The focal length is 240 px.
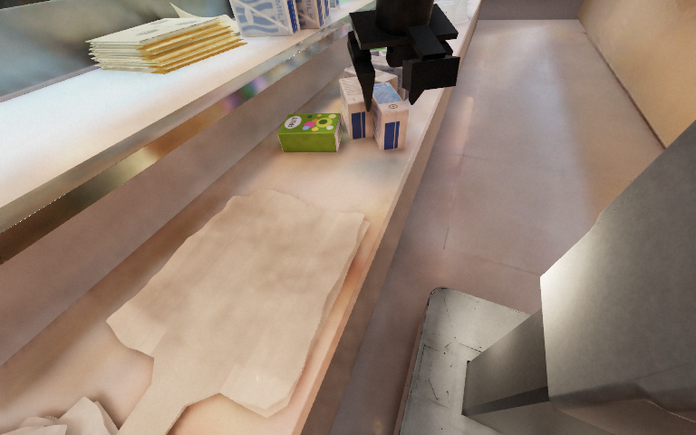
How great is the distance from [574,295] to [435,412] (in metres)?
0.495

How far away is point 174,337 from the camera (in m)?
0.209

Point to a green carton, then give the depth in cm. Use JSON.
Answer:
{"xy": [318, 131], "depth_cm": 37.2}

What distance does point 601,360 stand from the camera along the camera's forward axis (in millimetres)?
207

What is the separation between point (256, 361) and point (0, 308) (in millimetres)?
223

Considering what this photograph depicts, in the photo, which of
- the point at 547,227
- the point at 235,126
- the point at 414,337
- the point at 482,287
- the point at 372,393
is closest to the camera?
the point at 235,126

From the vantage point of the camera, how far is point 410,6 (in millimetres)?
226

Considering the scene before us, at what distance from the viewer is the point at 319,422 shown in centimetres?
57.9

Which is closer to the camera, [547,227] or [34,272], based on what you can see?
[34,272]

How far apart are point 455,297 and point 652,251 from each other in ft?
2.028

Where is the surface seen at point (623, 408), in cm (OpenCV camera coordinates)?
(21.8, 15.1, 19.3)

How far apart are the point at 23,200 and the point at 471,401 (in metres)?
0.739

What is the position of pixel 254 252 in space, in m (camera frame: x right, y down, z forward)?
(-0.101, 0.038, 0.264)

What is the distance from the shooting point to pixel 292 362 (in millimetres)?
191

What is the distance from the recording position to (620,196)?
237 millimetres

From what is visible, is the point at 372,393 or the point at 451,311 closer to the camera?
the point at 451,311

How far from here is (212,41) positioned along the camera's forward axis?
0.400 meters

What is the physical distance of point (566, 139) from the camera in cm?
166.1

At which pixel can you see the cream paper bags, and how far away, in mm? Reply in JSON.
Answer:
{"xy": [115, 37], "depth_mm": 360}
